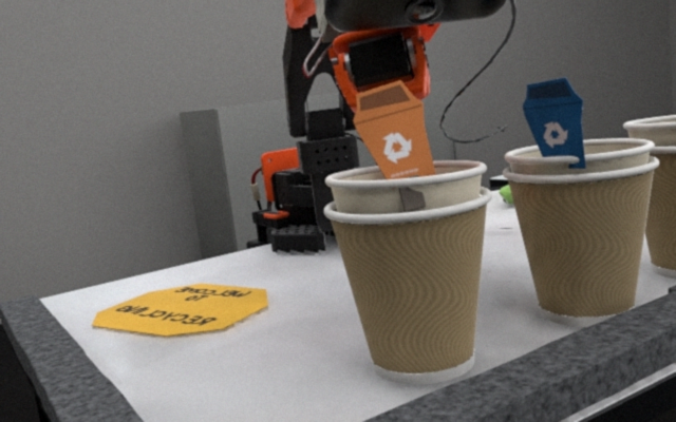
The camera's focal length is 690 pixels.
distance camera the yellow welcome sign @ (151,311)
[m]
About 0.512 meters
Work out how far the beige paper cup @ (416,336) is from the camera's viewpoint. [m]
About 0.331 meters
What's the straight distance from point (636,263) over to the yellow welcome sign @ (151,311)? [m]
About 0.332 meters
